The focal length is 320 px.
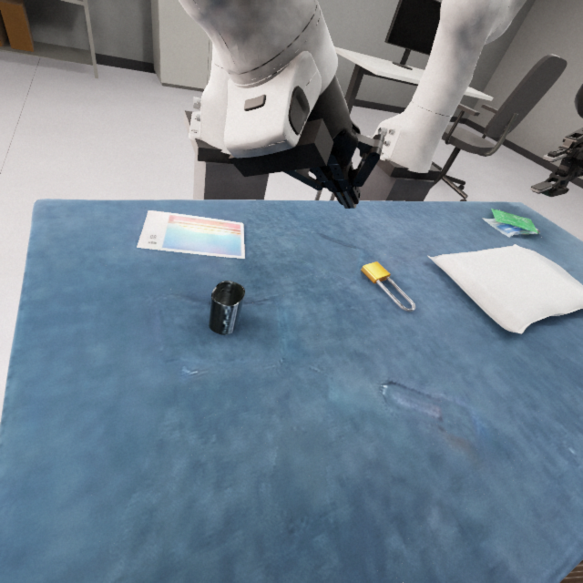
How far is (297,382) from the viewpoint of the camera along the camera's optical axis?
1.119 ft

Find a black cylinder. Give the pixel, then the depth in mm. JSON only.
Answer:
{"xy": [221, 308], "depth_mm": 329}

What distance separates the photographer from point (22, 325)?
0.312 m

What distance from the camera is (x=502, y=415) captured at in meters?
0.376

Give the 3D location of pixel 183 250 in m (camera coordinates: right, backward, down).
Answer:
(-0.150, -0.444, -0.058)

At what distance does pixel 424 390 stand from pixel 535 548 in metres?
0.156

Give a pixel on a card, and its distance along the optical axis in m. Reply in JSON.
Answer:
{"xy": [187, 235], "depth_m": 0.469}

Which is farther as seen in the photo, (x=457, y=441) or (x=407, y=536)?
(x=457, y=441)

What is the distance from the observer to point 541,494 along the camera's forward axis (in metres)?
0.318

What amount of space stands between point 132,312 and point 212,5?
0.284 metres

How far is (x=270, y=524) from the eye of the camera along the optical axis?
247 millimetres

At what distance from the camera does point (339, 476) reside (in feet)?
0.930

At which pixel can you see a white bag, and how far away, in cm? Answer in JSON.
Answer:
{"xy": [501, 278], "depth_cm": 53.6}

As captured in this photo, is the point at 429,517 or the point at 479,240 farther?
the point at 479,240

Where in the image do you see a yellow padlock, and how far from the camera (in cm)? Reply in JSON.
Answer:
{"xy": [376, 272], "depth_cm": 49.8}

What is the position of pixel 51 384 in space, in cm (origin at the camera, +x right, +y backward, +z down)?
(-21.0, -28.0, 8.2)

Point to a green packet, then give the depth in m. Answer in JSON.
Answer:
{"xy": [530, 226], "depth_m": 0.780}

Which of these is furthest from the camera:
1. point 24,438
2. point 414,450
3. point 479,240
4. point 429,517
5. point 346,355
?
point 479,240

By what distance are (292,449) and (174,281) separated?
0.242 m

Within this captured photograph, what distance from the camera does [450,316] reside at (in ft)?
1.594

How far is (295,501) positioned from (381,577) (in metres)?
0.080

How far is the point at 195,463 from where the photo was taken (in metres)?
0.264
